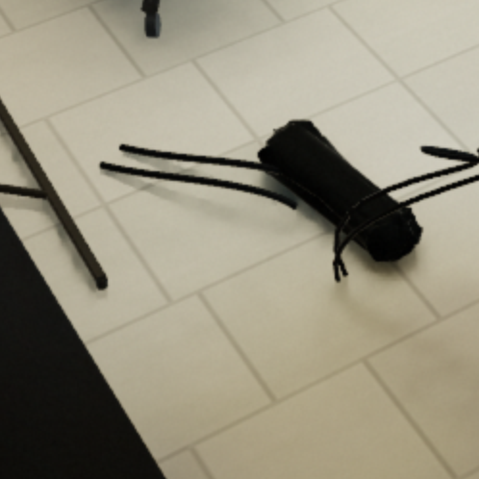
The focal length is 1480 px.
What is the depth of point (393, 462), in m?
2.528
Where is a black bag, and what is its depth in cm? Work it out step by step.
Pixel: (326, 191)
Edge pixels: (295, 194), (336, 150)
Apparent size = sqrt((336 - 295)^2 + (194 - 150)^2) = 60 px
Physical size: about 12.1 cm
Depth = focal length * physical size / apparent size = 1480 * 12.1 / 60 = 298.5 cm
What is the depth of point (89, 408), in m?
2.195
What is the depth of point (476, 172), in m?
3.024
